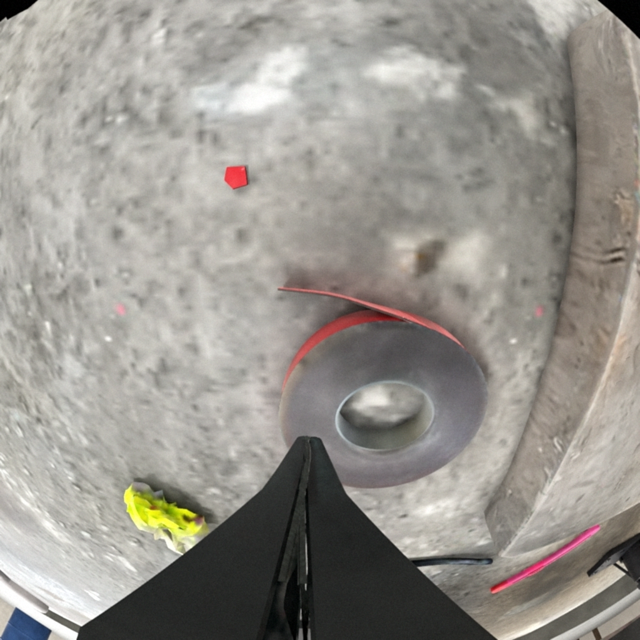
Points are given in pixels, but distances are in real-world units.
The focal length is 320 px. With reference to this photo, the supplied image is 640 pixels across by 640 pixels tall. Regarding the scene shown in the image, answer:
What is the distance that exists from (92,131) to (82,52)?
0.155 ft

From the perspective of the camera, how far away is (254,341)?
0.130m

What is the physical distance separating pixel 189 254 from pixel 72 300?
71 millimetres

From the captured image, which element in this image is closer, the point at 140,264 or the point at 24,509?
the point at 140,264

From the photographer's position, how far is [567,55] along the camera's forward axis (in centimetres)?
8.1

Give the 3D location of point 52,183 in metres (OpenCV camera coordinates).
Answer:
(-0.126, -0.064, 0.105)

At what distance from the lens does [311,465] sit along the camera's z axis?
7.2cm

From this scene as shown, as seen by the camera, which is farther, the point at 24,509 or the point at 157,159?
the point at 24,509

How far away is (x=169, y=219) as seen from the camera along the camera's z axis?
0.113 metres

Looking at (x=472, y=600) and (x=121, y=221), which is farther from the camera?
(x=472, y=600)

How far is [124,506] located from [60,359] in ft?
0.401

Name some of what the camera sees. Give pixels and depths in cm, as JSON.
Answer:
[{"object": "yellow wrapper scrap", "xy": [152, 507], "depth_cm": 15.4}, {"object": "thin black stick", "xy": [430, 560], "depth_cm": 18.9}, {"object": "red scrap", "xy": [235, 180], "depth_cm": 10.6}, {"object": "pink utility knife", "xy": [521, 575], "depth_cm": 21.8}, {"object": "tape roll", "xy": [427, 359], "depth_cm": 11.7}]

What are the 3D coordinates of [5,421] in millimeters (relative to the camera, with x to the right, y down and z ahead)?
(-248, 80, 159)

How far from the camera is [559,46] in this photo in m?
0.079

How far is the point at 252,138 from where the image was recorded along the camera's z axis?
10.3 cm

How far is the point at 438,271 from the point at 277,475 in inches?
3.70

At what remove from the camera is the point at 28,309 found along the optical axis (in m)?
0.126

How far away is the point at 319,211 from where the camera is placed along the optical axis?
112 mm
